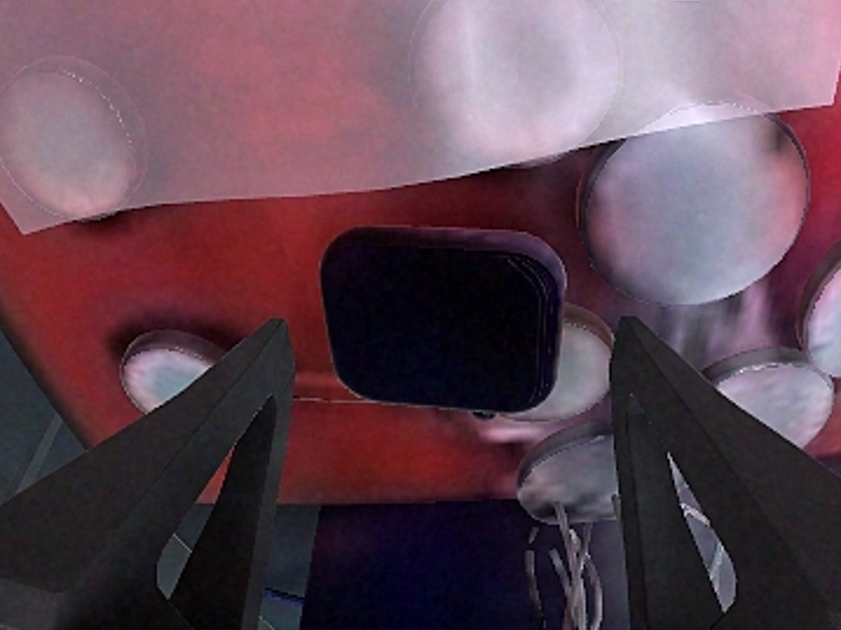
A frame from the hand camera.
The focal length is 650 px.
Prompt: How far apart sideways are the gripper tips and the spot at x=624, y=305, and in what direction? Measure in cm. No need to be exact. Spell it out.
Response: Four centimetres to the right

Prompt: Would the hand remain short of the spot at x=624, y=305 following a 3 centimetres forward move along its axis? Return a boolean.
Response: False

